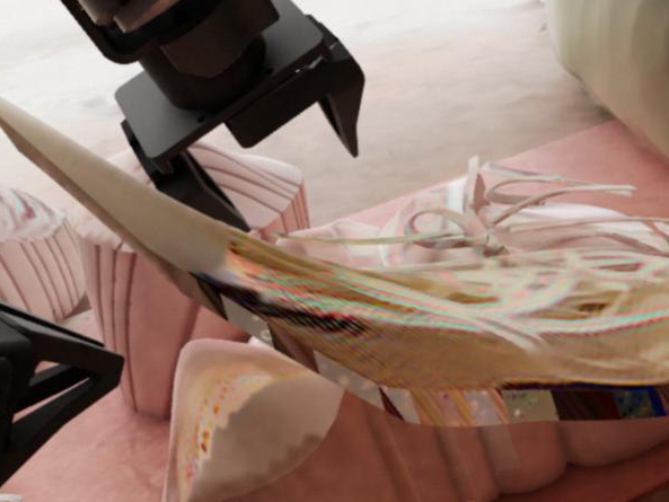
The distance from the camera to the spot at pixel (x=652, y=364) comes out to 16.6 inches.
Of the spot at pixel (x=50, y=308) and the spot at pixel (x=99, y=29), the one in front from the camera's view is the spot at pixel (x=99, y=29).
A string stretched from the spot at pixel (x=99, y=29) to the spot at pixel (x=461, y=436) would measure 11.3 inches.
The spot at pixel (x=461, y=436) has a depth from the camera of 20.1 inches.
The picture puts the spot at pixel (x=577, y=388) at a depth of 15.2 inches.
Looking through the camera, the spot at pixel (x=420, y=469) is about 20.0 inches away.
